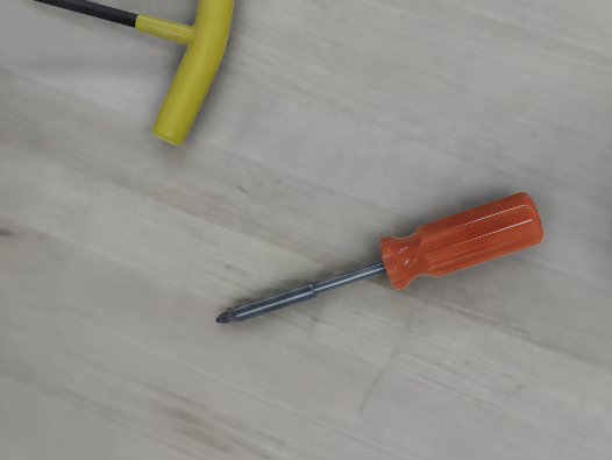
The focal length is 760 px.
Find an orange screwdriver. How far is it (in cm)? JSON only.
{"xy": [482, 242], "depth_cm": 39.8}
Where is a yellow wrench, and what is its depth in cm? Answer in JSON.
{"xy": [192, 85], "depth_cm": 44.3}
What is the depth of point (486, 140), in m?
0.439
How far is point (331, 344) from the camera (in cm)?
43.1
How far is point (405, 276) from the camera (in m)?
0.409
